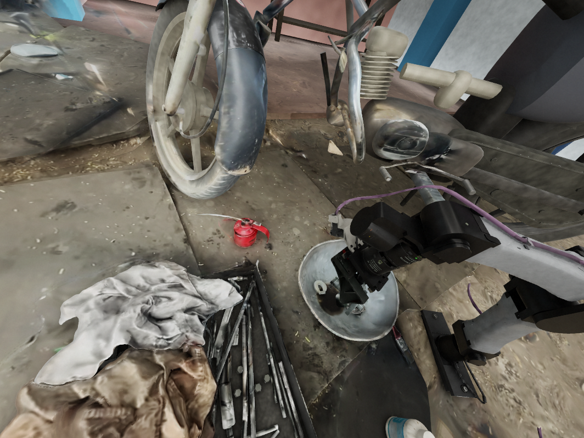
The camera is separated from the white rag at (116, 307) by 42.5cm.
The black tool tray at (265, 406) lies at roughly 46.8cm from the camera.
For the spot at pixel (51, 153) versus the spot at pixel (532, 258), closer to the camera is the spot at pixel (532, 258).
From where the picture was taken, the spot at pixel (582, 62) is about 39.2cm away.
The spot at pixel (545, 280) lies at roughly 33.1cm from the camera.
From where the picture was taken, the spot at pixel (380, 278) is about 43.0cm away.
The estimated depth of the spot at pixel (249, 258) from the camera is 65.9cm.
